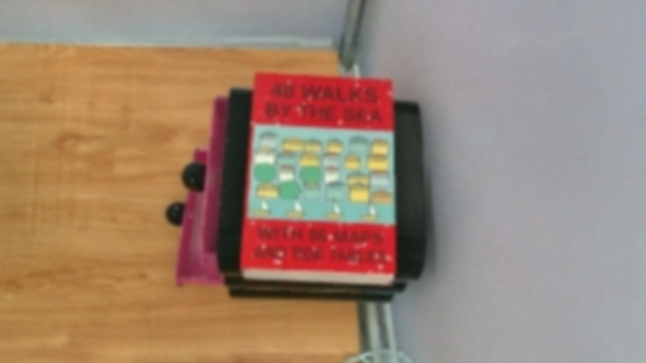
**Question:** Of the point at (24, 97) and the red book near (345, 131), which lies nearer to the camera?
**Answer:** red book near (345, 131)

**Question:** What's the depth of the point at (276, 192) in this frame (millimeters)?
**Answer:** 437

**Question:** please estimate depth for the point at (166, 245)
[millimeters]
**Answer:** 616

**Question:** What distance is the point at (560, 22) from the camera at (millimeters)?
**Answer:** 283

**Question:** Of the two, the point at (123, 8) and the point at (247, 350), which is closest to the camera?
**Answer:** point at (247, 350)

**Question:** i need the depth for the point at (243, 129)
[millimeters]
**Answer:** 483

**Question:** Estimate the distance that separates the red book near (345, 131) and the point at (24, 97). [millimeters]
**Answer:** 475

